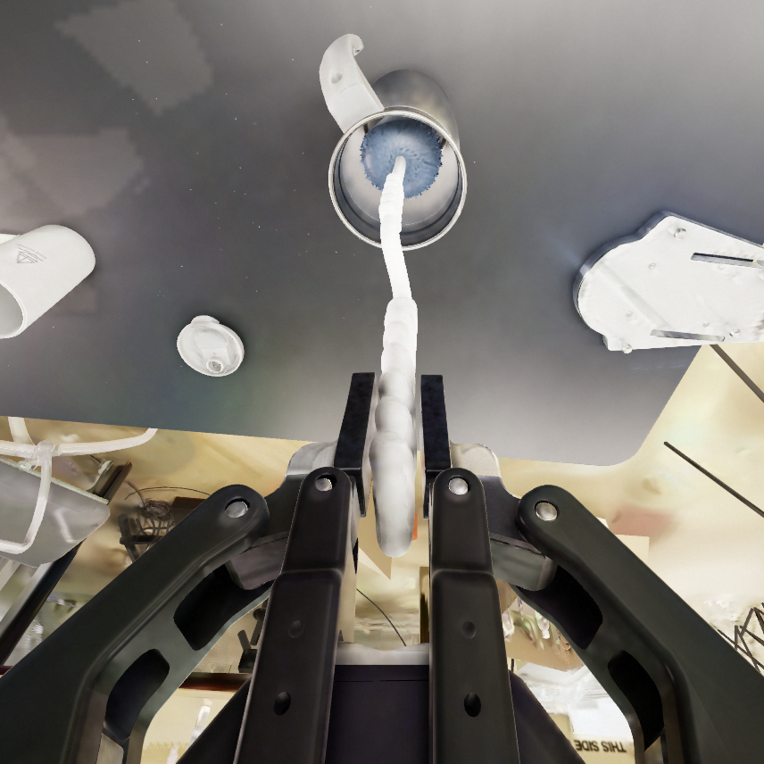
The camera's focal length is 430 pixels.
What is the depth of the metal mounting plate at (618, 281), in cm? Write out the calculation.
Real span ≈ 16.5 cm
Edges: (672, 347), (713, 227)
Span in the image = √((713 − 672)² + (347 − 227)²) = 127 px
Distance = focal length × real span ÷ span in the image = 430 × 16.5 ÷ 127 = 55.9 cm
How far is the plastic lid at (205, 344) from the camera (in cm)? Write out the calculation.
Real span ≈ 8.6 cm
Edges: (183, 330), (239, 366)
Span in the image = √((239 − 183)² + (366 − 330)²) = 67 px
Distance = focal length × real span ÷ span in the image = 430 × 8.6 ÷ 67 = 55.2 cm
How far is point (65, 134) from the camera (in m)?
0.460
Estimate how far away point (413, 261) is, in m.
0.540
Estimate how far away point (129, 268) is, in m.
0.547
